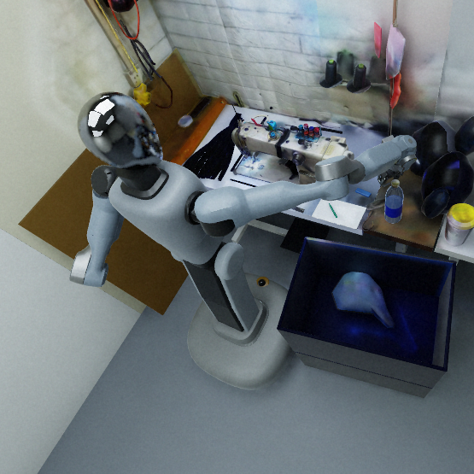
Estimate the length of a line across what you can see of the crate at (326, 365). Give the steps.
True size ~ 60.7 cm
Edges: (299, 358), (428, 393)
Size in the image = sqrt((428 - 299)**2 + (393 - 358)**2) = 134 px
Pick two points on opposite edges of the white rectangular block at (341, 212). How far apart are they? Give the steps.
True size ~ 20.0 cm
Edges: (316, 205), (361, 218)
Size in the image = sqrt((361 - 316)**2 + (218 - 205)**2) = 47 px
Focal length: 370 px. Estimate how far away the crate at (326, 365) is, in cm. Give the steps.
Depth = focal length * true size / size in the image = 370 * 60.7 / 134 = 167.6 cm
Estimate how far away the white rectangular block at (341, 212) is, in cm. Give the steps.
Depth = focal length * true size / size in the image = 370 * 20.0 / 47 = 157.4 cm
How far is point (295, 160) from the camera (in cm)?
150.9
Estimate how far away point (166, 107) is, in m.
1.922
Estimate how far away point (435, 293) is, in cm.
167.9
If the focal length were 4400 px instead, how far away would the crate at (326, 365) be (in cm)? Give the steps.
Depth = focal length * true size / size in the image = 4400 * 60.7 / 134 = 1993.1 cm
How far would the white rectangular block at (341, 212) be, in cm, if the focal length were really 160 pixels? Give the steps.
Depth = focal length * true size / size in the image = 160 * 20.0 / 47 = 68.1 cm
